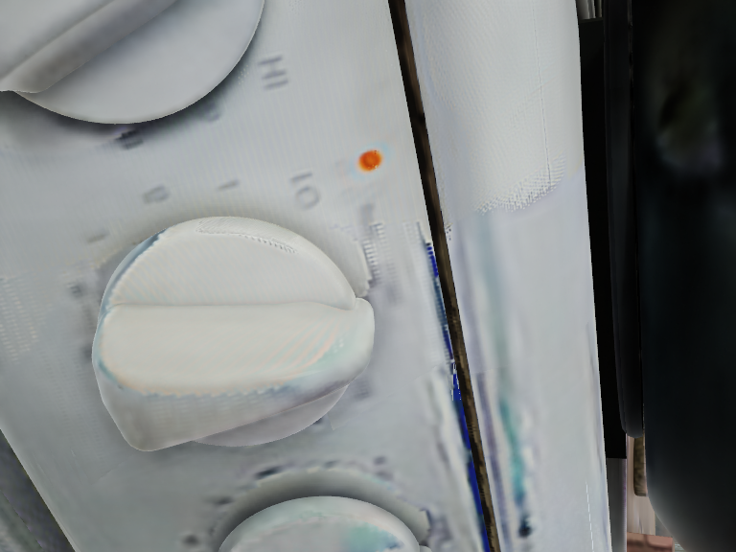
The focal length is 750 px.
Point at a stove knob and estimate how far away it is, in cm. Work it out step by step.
Location: (212, 321)
Edges: (94, 338), (374, 323)
Apparent size = sqrt((374 - 94)^2 + (338 - 323)^2) = 280 px
Physical size: about 5.0 cm
Distance from the camera = focal length * physical size / apparent size = 750 * 5.0 / 280 = 13.4 cm
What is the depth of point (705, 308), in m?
0.189
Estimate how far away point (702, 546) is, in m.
0.236
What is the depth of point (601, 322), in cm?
30.8
